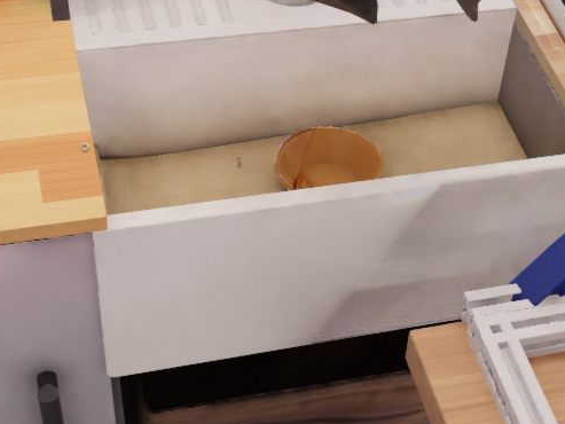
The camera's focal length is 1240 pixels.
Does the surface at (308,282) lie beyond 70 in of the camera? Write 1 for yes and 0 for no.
0
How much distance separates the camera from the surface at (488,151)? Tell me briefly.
Roughly 36.9 in.
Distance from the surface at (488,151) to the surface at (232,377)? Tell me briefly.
Approximately 12.5 in.
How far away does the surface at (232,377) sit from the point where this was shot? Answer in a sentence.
It's 43.0 in away.
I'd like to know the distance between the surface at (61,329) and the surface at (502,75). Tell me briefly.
Just about 15.4 in.
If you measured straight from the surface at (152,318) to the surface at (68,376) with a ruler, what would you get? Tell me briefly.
Close to 3.1 in.
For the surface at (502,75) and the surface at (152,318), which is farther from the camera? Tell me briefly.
The surface at (502,75), I'd say.
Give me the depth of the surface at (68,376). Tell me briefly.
Close to 33.7 in.
